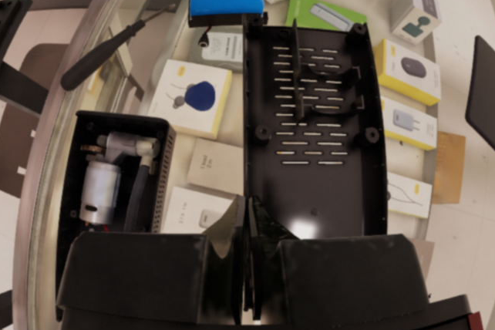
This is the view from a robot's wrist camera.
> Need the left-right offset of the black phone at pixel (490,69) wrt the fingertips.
right: 33.5 cm
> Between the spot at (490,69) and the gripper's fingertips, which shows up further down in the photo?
the gripper's fingertips
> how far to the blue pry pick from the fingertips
approx. 12.1 cm
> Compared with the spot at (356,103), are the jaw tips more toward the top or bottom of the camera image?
bottom
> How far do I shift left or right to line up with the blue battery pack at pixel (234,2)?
left: 1.0 cm
